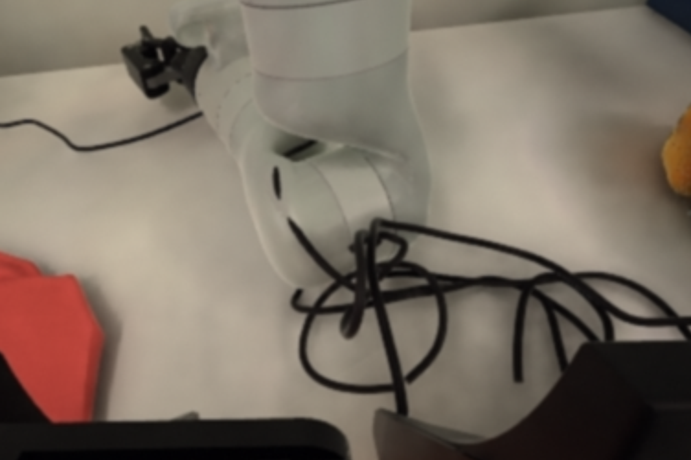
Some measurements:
Q1. For alignment with the spot at pixel (0, 313), is a left correction of the hand required?
A1. yep

Q2. Is the fingertip distance to the spot at pixel (65, 367) shorter than 80 millimetres?
A2. nope

Q3. Given the gripper's current pointing direction, how far ahead of the fingertips is the spot at pixel (0, 313) (millimetres)?
A3. 100

